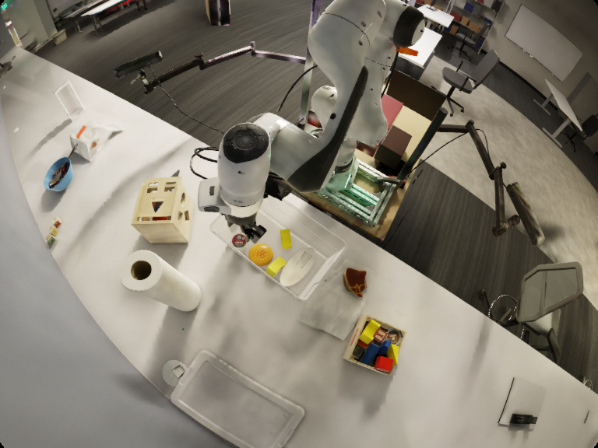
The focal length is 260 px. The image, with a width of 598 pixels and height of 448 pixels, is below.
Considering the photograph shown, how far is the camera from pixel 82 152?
843 mm

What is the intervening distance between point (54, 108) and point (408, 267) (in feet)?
7.487

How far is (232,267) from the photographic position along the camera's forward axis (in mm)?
733

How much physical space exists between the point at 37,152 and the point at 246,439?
174.8 centimetres

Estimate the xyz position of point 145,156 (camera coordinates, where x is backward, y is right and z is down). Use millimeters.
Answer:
(-891, -630, -276)

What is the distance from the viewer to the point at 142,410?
0.395 m

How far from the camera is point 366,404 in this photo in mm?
582

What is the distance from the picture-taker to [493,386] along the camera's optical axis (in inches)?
23.31

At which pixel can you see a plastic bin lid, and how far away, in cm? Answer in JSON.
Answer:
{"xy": [259, 425], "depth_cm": 53.1}

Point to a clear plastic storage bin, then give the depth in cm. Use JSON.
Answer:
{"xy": [320, 240], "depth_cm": 73.0}

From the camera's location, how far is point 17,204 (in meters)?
0.610

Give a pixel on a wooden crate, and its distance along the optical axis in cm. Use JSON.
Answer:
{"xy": [353, 341], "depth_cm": 63.2}

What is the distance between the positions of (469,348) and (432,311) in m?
0.213

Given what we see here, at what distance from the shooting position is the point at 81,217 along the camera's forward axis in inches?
29.53

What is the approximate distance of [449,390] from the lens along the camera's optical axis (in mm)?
597

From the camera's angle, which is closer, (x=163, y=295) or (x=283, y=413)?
(x=163, y=295)

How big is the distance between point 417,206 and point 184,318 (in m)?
2.118

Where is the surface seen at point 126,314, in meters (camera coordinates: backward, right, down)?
(-0.630, -0.533, 0.281)

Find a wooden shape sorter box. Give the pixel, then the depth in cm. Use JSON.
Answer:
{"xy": [145, 199], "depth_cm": 66.2}

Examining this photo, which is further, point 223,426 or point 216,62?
point 216,62

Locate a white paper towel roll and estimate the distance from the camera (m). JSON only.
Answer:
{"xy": [145, 267], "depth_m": 0.471}

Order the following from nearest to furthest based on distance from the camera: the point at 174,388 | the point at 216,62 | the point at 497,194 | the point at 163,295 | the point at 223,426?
the point at 163,295 < the point at 223,426 < the point at 174,388 < the point at 497,194 < the point at 216,62
